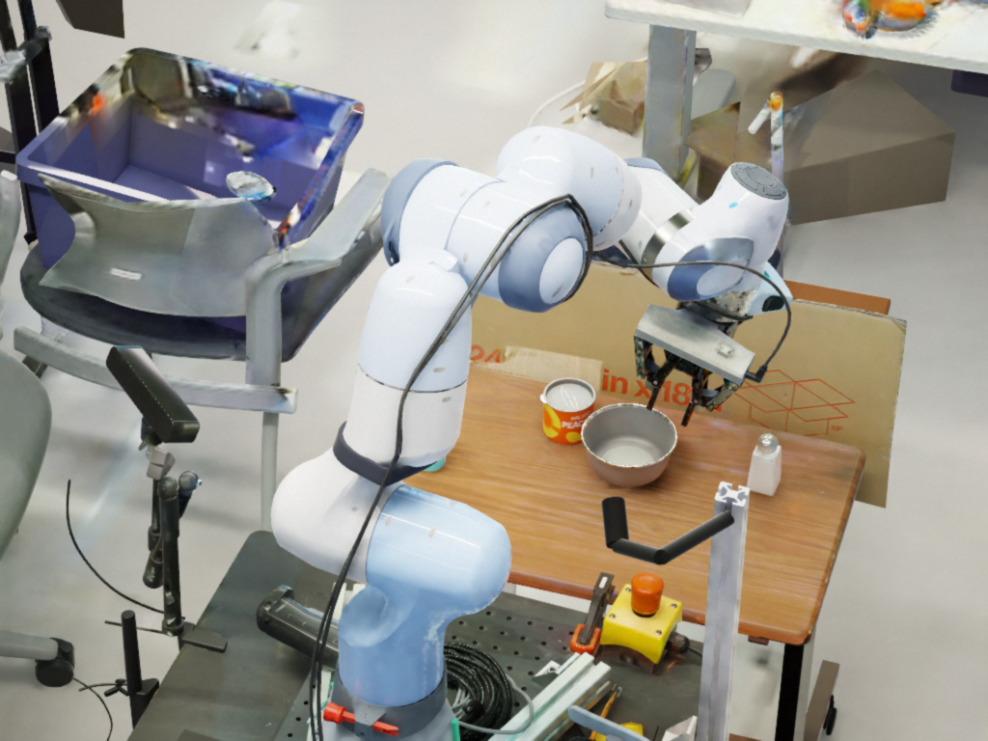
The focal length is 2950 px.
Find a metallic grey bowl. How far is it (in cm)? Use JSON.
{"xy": [635, 459], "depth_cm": 365.9}
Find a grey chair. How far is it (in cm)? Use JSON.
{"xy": [127, 282], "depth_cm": 407.5}
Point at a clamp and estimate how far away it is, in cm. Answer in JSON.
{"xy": [589, 636], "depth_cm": 341.0}
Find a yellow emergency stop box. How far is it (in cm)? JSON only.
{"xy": [644, 621], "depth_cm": 337.7}
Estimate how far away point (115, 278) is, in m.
4.069
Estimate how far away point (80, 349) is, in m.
4.995
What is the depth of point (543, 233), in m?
2.839
